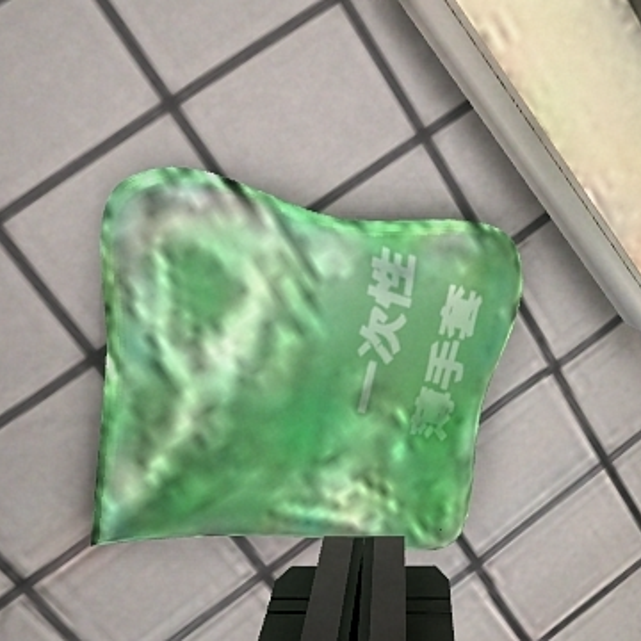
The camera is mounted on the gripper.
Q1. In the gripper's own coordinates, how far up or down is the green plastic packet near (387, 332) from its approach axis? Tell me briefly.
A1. Shift 1.9 centimeters up.

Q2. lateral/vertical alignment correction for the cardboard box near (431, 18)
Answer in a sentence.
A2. Getting the TCP in line with the cardboard box near (431, 18) takes 1.2 centimeters right and 9.3 centimeters up.

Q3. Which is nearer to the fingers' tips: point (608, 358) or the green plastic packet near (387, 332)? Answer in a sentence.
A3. Of point (608, 358) and the green plastic packet, the manipulator's fingertips sit nearer to the green plastic packet.

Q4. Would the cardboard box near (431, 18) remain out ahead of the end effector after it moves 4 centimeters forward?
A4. Yes.

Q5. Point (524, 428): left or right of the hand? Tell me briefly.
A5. Relative to the gripper, point (524, 428) is on the right.

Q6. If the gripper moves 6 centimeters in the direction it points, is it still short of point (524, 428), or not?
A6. Yes.

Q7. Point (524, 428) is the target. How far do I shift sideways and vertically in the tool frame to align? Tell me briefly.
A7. It's 3.8 centimeters right and 1.7 centimeters down.

